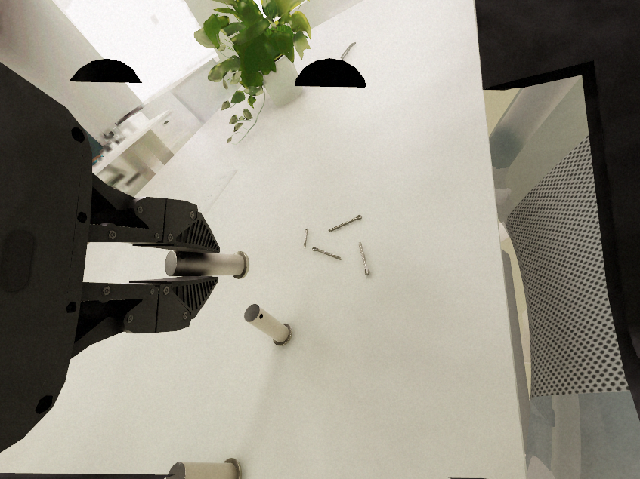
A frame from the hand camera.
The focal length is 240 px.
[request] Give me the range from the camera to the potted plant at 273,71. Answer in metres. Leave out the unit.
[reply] 0.772
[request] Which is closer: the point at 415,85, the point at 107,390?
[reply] point at 107,390
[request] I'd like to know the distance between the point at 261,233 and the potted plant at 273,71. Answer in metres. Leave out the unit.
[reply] 0.628
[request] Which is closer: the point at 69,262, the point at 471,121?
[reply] point at 69,262
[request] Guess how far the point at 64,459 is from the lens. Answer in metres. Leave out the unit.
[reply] 0.300
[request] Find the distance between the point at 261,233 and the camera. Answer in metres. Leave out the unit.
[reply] 0.438
